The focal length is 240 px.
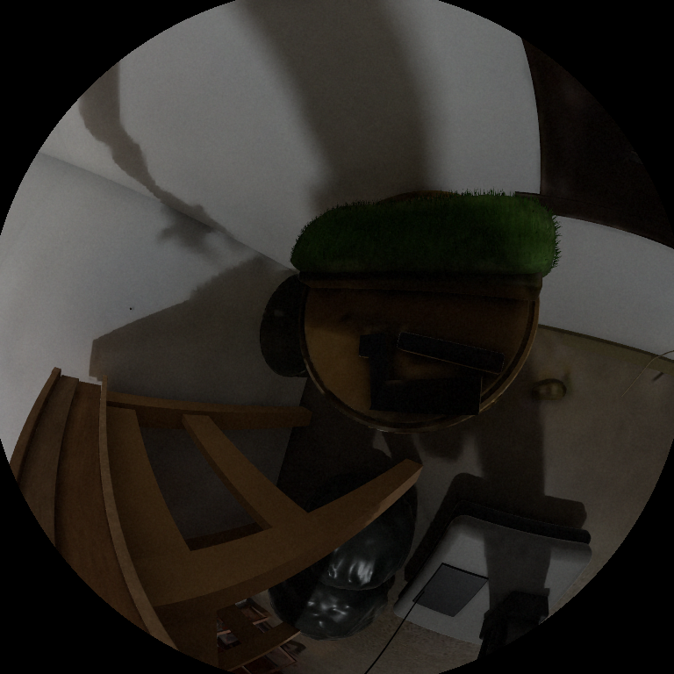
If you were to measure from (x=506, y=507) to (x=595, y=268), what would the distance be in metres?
0.70

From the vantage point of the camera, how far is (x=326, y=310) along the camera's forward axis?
1.001 ft

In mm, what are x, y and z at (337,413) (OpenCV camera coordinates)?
(2, 307, 936)

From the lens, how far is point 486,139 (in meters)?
0.15

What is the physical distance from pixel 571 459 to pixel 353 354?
0.77 meters

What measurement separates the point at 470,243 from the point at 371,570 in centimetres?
73.5

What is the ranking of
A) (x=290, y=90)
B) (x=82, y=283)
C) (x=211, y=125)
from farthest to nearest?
(x=82, y=283), (x=211, y=125), (x=290, y=90)

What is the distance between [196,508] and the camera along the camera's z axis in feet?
2.30

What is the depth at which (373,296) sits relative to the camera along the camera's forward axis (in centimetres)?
26.8

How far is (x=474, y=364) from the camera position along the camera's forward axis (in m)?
0.18

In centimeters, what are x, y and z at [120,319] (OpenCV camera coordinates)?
(-57.0, -4.7, 45.8)

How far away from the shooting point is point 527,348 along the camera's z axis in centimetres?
16.2

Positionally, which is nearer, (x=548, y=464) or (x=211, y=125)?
(x=211, y=125)

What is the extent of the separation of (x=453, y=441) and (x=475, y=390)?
0.62 m

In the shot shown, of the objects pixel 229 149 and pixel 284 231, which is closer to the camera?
pixel 229 149

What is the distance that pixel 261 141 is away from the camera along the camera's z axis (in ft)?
0.79

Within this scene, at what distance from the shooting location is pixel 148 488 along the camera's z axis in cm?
25.2

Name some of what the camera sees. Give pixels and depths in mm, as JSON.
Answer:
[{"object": "dark bar", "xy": [411, 341], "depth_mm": 215}]
